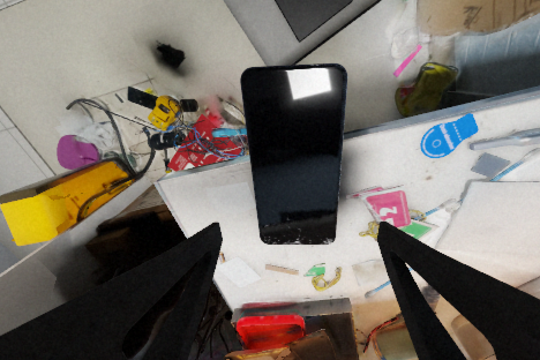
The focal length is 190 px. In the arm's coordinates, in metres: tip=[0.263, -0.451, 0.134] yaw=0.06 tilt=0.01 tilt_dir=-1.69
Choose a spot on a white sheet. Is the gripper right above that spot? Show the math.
White sheet: at (531, 212)
Where the gripper would land: (297, 177)
Error right in the image ≈ 0.213 m
Error up in the image ≈ -0.044 m
Image right, in the arm's axes = (cos(yaw), sin(yaw)) = (cos(0.06), sin(0.06)) = (0.998, 0.060)
Image up, in the arm's axes = (-sin(yaw), cos(yaw)) = (-0.060, 0.998)
Move = error right × image right + error up × image up = 0.213 × (0.998, 0.060) + (-0.044) × (-0.060, 0.998) = (0.215, -0.031) m
Target = tip + move = (0.263, -0.451) + (0.215, -0.031) = (0.478, -0.482) m
Distance to move = √(0.215² + (-0.031)²) = 0.217 m
Lined up (within 0.02 m)? 0.217 ≥ 0.02, so no
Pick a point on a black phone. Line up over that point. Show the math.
Black phone: at (304, 135)
Where the gripper would land: (297, 177)
Error right in the image ≈ 0.006 m
Error up in the image ≈ 0.037 m
Image right, in the arm's axes = (cos(yaw), sin(yaw)) = (cos(0.06), sin(0.06)) = (0.998, 0.060)
Image up, in the arm's axes = (-sin(yaw), cos(yaw)) = (-0.060, 0.998)
Move = error right × image right + error up × image up = 0.006 × (0.998, 0.060) + 0.037 × (-0.060, 0.998) = (0.004, 0.037) m
Target = tip + move = (0.263, -0.451) + (0.004, 0.037) = (0.267, -0.414) m
Distance to move = √(0.004² + 0.037²) = 0.037 m
Lined up already (within 0.02 m)? 0.037 ≥ 0.02, so no
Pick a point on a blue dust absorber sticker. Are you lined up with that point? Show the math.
Blue dust absorber sticker: at (441, 141)
Where the gripper would land: (297, 177)
Error right in the image ≈ 0.117 m
Error up in the image ≈ 0.027 m
Image right, in the arm's axes = (cos(yaw), sin(yaw)) = (cos(0.06), sin(0.06)) = (0.998, 0.060)
Image up, in the arm's axes = (-sin(yaw), cos(yaw)) = (-0.060, 0.998)
Move = error right × image right + error up × image up = 0.117 × (0.998, 0.060) + 0.027 × (-0.060, 0.998) = (0.115, 0.034) m
Target = tip + move = (0.263, -0.451) + (0.115, 0.034) = (0.378, -0.417) m
Distance to move = √(0.115² + 0.034²) = 0.120 m
Lined up (within 0.02 m)? 0.120 ≥ 0.02, so no
